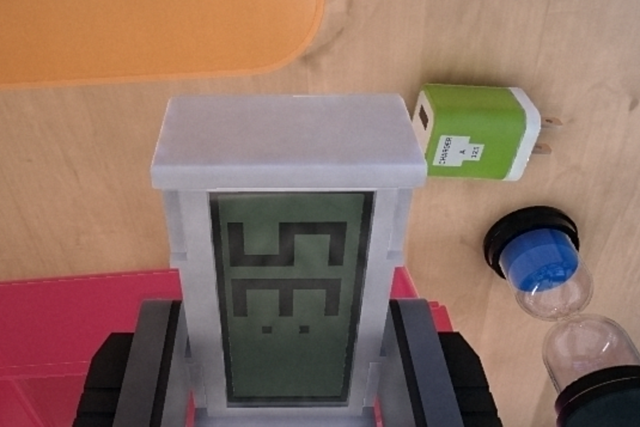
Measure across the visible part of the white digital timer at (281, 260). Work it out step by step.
Actual span: about 3.3 cm
Opposite edges: (169, 260), (404, 260)
Span in the image = 404 - 169 = 235 px
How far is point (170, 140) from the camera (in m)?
0.074
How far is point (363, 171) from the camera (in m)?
0.070
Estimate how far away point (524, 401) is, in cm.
38.9
